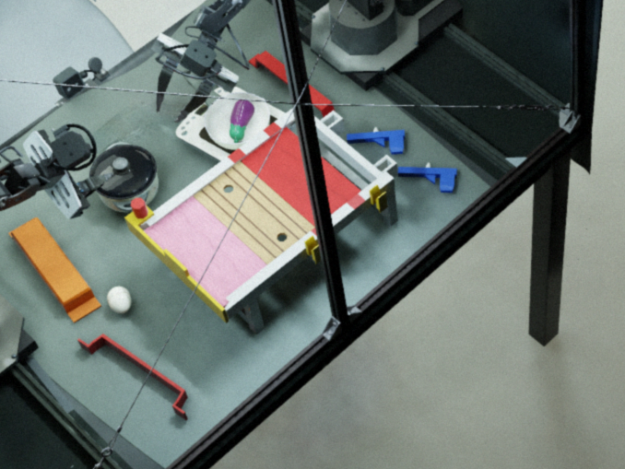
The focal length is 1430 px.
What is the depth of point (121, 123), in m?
2.675
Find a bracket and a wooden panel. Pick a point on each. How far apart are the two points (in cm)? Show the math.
Bracket: pixel (446, 181), depth ≈ 256.9 cm
Wooden panel: pixel (253, 217), depth ≈ 240.4 cm
Difference across the image ≈ 33.1 cm
Depth difference = 256.9 - 240.4 = 16.5 cm
Straight-line distance = sqrt(difference across the image^2 + depth difference^2) = sqrt(33.1^2 + 16.5^2) = 37.0 cm
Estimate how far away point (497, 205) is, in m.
2.556
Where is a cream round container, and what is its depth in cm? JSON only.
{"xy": [118, 205], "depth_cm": 251.5}
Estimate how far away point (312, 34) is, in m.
2.730
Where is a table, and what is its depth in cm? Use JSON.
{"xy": [377, 194], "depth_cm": 241.2}
